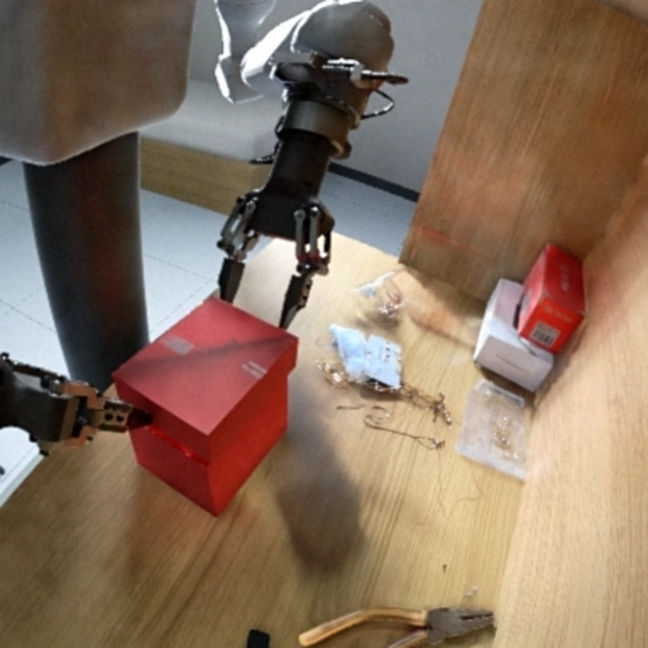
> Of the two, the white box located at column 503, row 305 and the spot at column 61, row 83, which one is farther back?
The white box located at column 503, row 305 is deeper.
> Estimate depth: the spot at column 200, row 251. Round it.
The depth is 206 cm.
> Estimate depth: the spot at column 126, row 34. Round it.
About 32 cm.
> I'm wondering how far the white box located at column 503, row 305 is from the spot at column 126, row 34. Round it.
Close to 57 cm.
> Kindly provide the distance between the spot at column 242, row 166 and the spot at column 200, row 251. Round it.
48 cm or so.
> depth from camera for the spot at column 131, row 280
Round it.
I'd say 50 cm.
